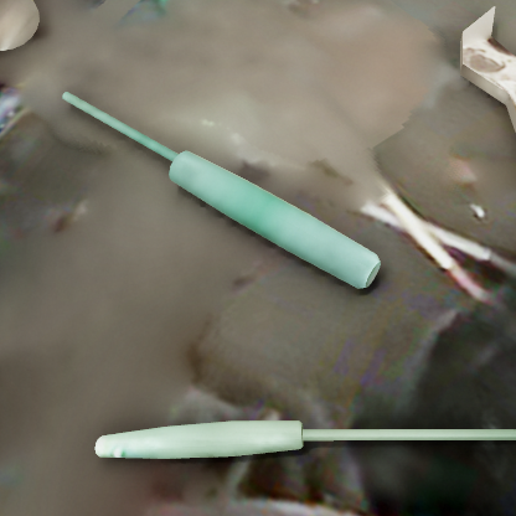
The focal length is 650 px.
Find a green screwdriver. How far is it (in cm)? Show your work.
Pixel: (354, 272)
Edge pixels: (208, 204), (227, 170)
Span in the image = sqrt((227 - 208)^2 + (204 - 170)^2) = 39 px
Physical span ≈ 1.5 cm
Distance = focal length * physical span / span in the image = 650 * 1.5 / 39 = 25.0 cm
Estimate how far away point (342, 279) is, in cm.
23.3
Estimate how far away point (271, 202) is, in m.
0.242
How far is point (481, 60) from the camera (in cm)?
28.6
